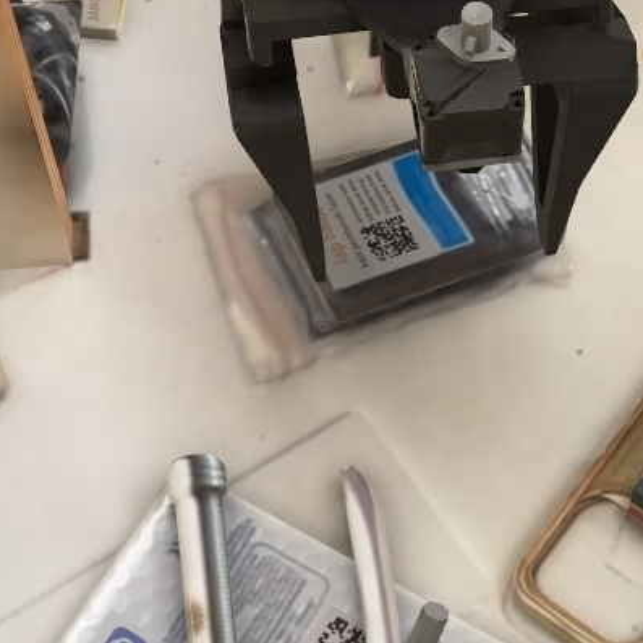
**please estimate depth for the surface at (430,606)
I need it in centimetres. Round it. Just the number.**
39

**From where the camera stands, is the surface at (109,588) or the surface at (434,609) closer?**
surface at (434,609)

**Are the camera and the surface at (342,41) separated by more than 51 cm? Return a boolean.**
true

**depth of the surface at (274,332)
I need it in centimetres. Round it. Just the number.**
77

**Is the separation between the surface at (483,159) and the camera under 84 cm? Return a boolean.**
true

